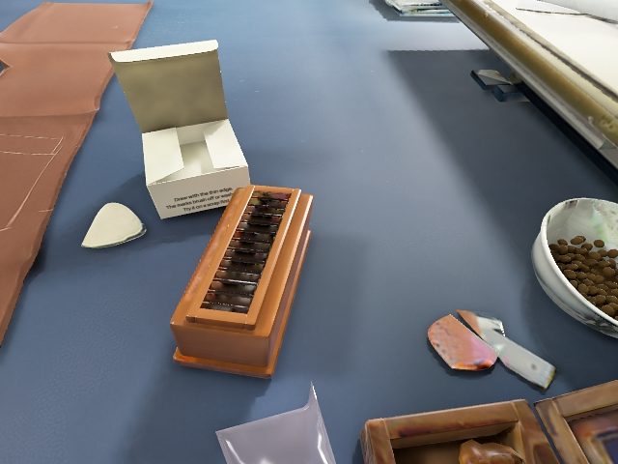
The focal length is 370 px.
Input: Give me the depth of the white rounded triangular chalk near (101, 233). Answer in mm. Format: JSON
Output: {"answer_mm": 342}
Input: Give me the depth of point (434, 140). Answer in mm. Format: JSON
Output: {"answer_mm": 482}
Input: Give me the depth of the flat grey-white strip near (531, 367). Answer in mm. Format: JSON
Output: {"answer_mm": 280}
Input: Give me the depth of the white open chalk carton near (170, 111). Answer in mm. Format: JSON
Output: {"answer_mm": 379}
